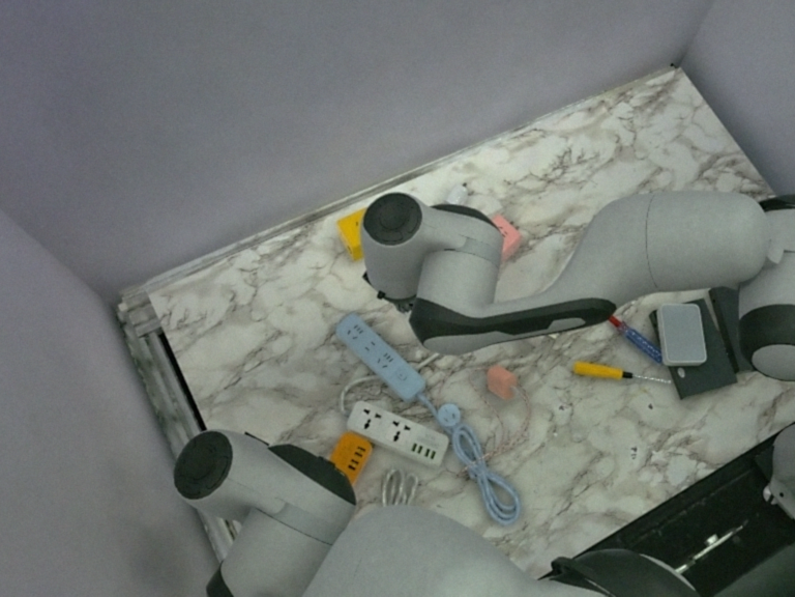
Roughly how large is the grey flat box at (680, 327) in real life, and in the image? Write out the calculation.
Actual size ≈ 10.8 cm
Edges: (677, 303), (685, 365)
Size in pixels = √((685 − 677)² + (365 − 303)²) = 63 px
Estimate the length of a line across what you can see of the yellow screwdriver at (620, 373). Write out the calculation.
Actual size ≈ 17.0 cm
Edges: (573, 366), (670, 382)
Size in pixels = √((670 − 573)² + (382 − 366)²) = 98 px
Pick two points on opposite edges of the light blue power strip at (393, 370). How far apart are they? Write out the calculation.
Actual size ≈ 19.1 cm
Edges: (341, 321), (425, 400)
Size in pixels = √((425 − 341)² + (400 − 321)²) = 115 px
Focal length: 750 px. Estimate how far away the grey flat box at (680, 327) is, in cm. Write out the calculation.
Distance from the camera = focal length × actual size / size in pixels = 750 × 10.8 / 63 = 128.6 cm
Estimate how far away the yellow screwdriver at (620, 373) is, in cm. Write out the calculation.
Distance from the camera = focal length × actual size / size in pixels = 750 × 17.0 / 98 = 130.1 cm
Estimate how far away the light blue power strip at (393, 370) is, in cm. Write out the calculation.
Distance from the camera = focal length × actual size / size in pixels = 750 × 19.1 / 115 = 124.6 cm
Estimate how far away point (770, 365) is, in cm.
76.4
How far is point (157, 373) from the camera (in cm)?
121.4
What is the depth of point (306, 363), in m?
1.227
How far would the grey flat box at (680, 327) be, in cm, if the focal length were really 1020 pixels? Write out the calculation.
Distance from the camera = focal length × actual size / size in pixels = 1020 × 10.8 / 63 = 174.9 cm
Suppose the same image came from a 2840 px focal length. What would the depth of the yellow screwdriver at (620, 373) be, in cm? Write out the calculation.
Distance from the camera = focal length × actual size / size in pixels = 2840 × 17.0 / 98 = 492.7 cm
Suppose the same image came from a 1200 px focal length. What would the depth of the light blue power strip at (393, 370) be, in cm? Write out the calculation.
Distance from the camera = focal length × actual size / size in pixels = 1200 × 19.1 / 115 = 199.3 cm
